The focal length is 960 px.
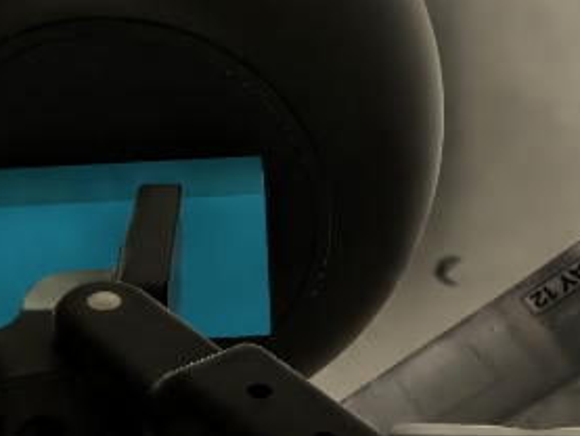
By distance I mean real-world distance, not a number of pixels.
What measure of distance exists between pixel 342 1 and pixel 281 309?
71 millimetres

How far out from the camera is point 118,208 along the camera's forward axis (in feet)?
0.60

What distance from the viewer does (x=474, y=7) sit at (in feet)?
0.86

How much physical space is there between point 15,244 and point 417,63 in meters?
0.10

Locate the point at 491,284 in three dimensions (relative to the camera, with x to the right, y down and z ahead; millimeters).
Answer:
(63, 21, 303)

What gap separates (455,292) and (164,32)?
0.15 m

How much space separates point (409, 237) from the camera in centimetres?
23.7

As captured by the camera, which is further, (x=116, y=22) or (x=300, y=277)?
(x=300, y=277)

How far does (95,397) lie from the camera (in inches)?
4.37

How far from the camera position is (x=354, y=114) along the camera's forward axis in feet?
0.68

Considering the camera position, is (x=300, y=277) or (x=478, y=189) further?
(x=478, y=189)

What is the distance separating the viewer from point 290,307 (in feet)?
0.73

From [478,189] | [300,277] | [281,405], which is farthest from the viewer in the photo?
[478,189]

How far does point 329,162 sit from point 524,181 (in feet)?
0.33

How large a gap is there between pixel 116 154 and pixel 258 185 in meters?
0.04

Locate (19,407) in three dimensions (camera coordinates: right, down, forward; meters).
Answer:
(-0.031, 0.021, 0.107)

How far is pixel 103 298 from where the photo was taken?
0.11 m

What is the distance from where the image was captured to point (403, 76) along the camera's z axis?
0.723 ft

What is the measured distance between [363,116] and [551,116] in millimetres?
92

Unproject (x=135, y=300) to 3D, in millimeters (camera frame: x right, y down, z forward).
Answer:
(-18, 10, 113)

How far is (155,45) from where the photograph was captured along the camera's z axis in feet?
0.64

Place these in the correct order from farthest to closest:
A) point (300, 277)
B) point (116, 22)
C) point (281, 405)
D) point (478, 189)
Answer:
point (478, 189)
point (300, 277)
point (116, 22)
point (281, 405)
